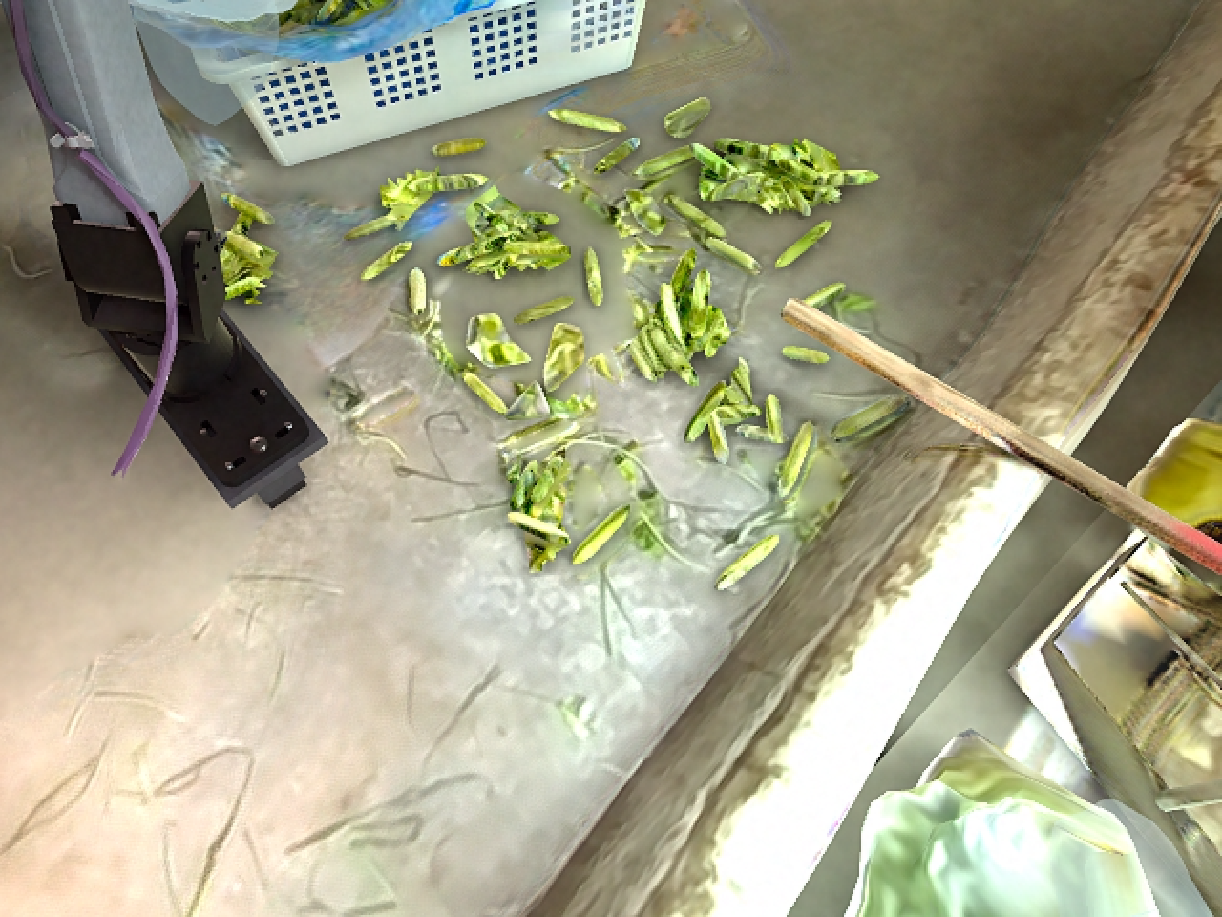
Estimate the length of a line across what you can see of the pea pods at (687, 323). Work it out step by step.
Physical span ≈ 10.6 cm
Opposite edges: (650, 380), (710, 288)
Span in the image = sqrt((710 - 650)^2 + (380 - 288)^2) = 110 px
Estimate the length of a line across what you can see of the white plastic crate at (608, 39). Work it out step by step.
Physical span ≈ 43.1 cm
Opposite edges: (250, 120), (645, 7)
Span in the image = sqrt((645 - 250)^2 + (120 - 7)^2) = 411 px
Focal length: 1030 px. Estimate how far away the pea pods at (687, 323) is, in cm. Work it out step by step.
Depth = focal length * physical span / span in the image = 1030 * 10.6 / 110 = 99.3 cm
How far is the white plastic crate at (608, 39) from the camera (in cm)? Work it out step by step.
Depth = focal length * physical span / span in the image = 1030 * 43.1 / 411 = 108.0 cm
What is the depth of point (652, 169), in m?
1.08
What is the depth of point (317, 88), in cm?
99.8
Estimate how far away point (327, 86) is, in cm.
100.1
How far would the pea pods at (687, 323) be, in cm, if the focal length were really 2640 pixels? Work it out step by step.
Depth = focal length * physical span / span in the image = 2640 * 10.6 / 110 = 254.4 cm
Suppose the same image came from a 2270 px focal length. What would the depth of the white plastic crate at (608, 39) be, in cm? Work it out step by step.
Depth = focal length * physical span / span in the image = 2270 * 43.1 / 411 = 238.0 cm
